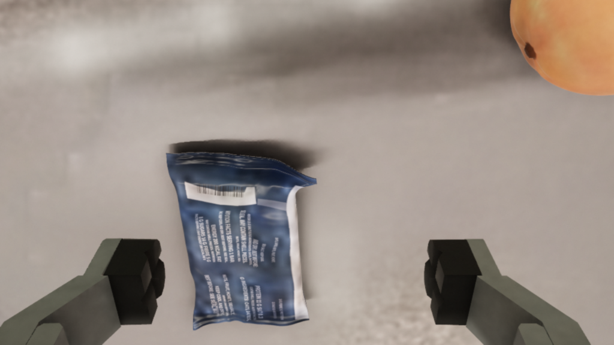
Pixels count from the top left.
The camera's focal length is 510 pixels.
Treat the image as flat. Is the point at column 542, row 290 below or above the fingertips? below
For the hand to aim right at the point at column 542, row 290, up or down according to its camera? down
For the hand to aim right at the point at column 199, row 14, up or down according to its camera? up
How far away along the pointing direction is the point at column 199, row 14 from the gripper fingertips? approximately 8.7 cm
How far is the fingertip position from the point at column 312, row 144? approximately 8.8 cm
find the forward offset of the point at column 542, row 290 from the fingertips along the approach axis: approximately 8.8 cm
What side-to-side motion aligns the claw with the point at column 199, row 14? left by 3.8 cm
